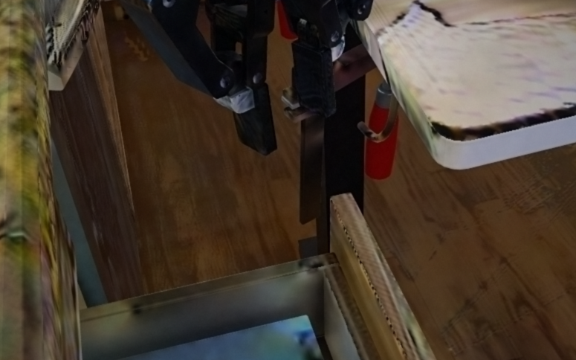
Q: Tell me if the surface at [525, 243] is beyond 330 centimeters from the camera. Format: JSON
A: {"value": false}
Q: What's the distance to the surface at [294, 324] from the camera position? In centimetres, please. Format: JSON
A: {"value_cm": 50}
Q: More than 470 centimeters between the camera and the surface at [280, 64]? Format: JSON
A: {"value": false}
Q: How much is the distance from the surface at [237, 172] to the surface at [285, 171]? In centimetres, please. Format: JSON
A: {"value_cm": 11}
Q: Along the viewing direction, how far away is the surface at [237, 172]? In centimetres, please. Format: JSON
A: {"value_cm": 163}
Q: distance from camera to the surface at [485, 170]? In centimetres, please. Format: JSON
A: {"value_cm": 160}
Q: So is the surface at [285, 171] further from the camera than 100 centimeters, would you say? Format: JSON
A: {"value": true}
